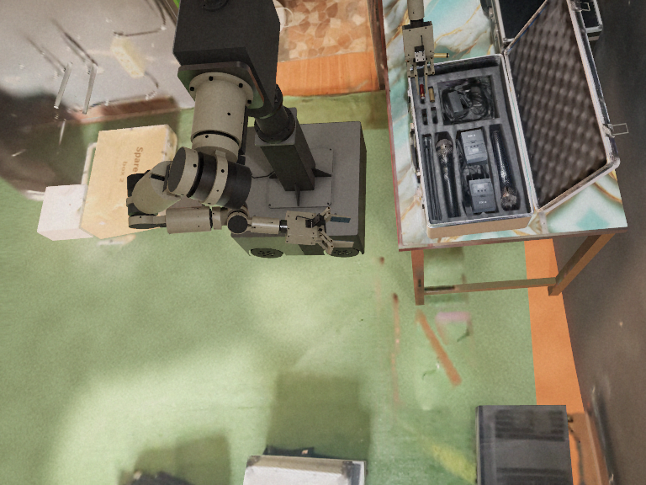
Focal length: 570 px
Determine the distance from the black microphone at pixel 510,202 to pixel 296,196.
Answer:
Close to 0.91 metres.
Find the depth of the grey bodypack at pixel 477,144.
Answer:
1.62 metres, roughly.
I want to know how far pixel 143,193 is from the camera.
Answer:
Depth: 1.37 metres.
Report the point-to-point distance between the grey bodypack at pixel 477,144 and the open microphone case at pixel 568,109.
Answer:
I get 0.29 metres.
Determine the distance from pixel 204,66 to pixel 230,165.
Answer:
Around 0.24 metres, point to point.
